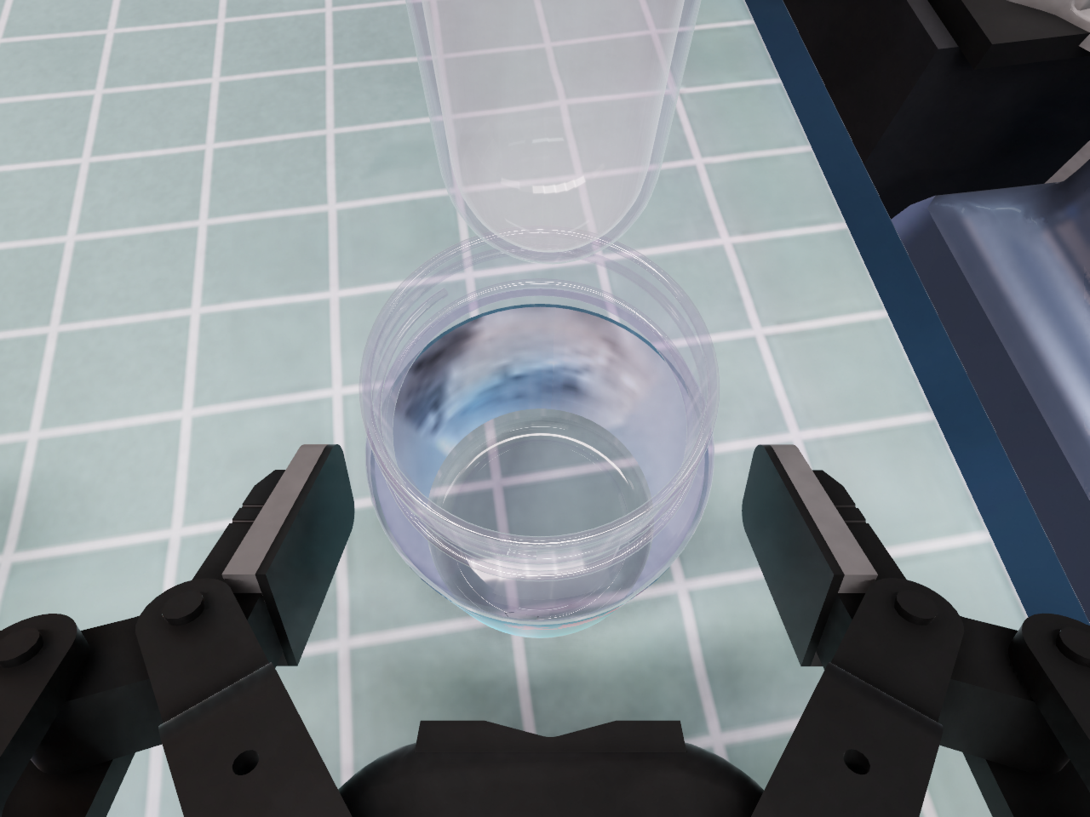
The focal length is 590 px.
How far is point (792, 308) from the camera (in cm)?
20.8
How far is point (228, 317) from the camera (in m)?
0.206
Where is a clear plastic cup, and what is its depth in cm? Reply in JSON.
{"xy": [561, 352], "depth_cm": 14.5}
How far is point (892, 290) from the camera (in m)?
0.215
